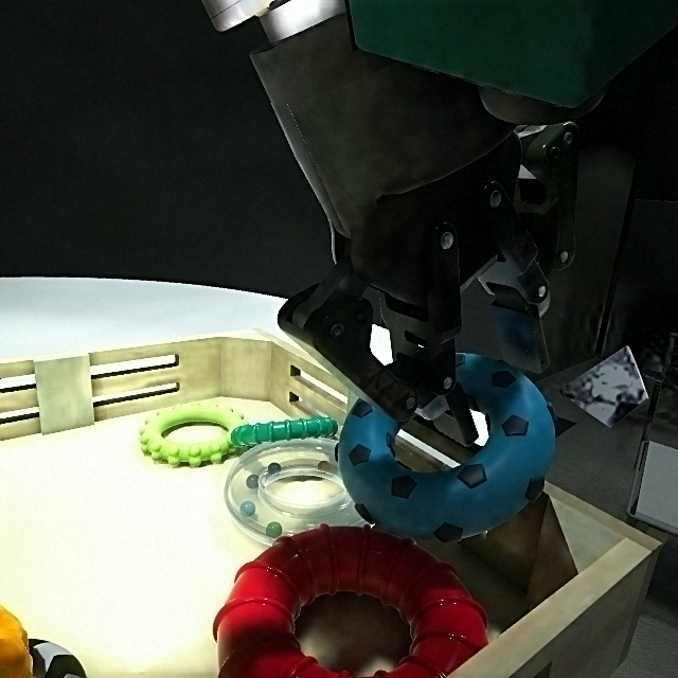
### What's the distance from my viewpoint to the pale yellow green ring at (213,452) (cm)? Reply in plain English.
Seen from the camera, the pale yellow green ring at (213,452) lies at a depth of 28.7 cm.

### Work out how far the pale yellow green ring at (213,452) is from the blue ring at (474,507). Answer in cm. Reply in plain English.
The actual distance between the pale yellow green ring at (213,452) and the blue ring at (474,507) is close to 16.3 cm.

### From this vantage point, how far off is the blue ring at (474,507) (cm)? Reply in plain English.
The blue ring at (474,507) has a depth from the camera of 18.0 cm.

### Looking at this photo, what's the depth of the spot at (457,262) (cm)? Reply in plain English.
The distance from the camera to the spot at (457,262) is 16.8 cm.

### What is the direct line distance between the spot at (238,74) and the spot at (412,617) (cm)? Reply in plain English.
The distance separating the spot at (238,74) and the spot at (412,617) is roughly 150.2 cm.

### the depth at the spot at (463,382) (cm)? Reply in plain English.
The spot at (463,382) lies at roughly 22.9 cm from the camera.

### Say the depth of the spot at (488,405). Answer in cm. Reply in plain English.
As far as I can tell, the spot at (488,405) is 21.5 cm from the camera.

### Could you tell me how far apart the spot at (488,405) and the spot at (353,202) really are (cm)? Reply in plain English.
The straight-line distance between the spot at (488,405) and the spot at (353,202) is 11.5 cm.

